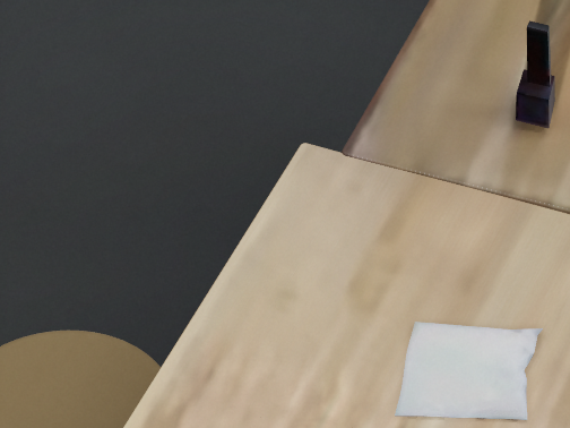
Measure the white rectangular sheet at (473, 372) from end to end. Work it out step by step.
True size ≈ 16.2 cm
Opposite edges: (403, 368), (525, 375)
Apparent size = √((525 - 403)² + (375 - 368)²) = 122 px
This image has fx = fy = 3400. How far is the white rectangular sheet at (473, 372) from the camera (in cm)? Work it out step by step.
Depth = focal length × true size / apparent size = 3400 × 16.2 / 122 = 451.5 cm
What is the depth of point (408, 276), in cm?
463.0
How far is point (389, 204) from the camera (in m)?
4.731
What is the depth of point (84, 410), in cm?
488.8
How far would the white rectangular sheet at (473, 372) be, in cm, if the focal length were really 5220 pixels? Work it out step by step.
Depth = focal length × true size / apparent size = 5220 × 16.2 / 122 = 693.1 cm
